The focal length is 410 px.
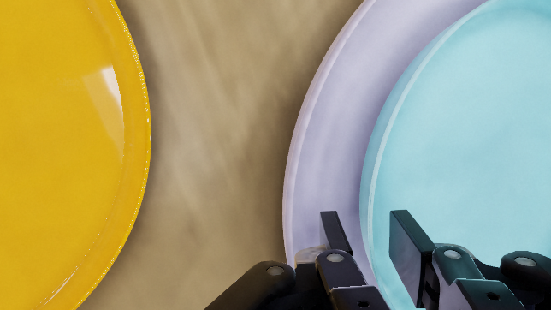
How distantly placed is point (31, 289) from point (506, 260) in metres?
0.156

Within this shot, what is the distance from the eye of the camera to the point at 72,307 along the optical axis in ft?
0.477

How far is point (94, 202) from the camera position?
0.483ft

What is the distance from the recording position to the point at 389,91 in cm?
18.7

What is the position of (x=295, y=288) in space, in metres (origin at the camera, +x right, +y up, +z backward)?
(0.006, -0.038, -0.118)

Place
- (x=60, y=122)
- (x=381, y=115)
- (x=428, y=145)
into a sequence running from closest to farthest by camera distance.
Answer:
(x=60, y=122), (x=381, y=115), (x=428, y=145)

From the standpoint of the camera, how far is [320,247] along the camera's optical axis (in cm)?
14.3

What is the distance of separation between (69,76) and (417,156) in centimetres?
15.1

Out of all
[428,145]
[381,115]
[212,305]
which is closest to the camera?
[212,305]

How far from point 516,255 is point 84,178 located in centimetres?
14.1

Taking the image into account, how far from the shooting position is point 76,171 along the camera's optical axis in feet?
0.468

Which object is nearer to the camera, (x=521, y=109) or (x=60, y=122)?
(x=60, y=122)

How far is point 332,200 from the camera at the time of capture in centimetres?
18.8

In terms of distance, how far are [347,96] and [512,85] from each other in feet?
0.318

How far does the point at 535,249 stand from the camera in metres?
0.250

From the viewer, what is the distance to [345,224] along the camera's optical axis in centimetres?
19.4

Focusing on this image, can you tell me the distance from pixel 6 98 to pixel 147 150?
4.5cm

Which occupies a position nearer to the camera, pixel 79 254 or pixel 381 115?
pixel 79 254

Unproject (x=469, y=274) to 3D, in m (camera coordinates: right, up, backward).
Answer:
(0.053, -0.033, -0.112)

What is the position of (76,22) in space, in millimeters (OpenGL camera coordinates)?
(-63, 42, -133)

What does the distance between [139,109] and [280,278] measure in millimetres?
74

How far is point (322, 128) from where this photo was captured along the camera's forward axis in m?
0.178

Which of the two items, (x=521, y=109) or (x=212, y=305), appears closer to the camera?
(x=212, y=305)
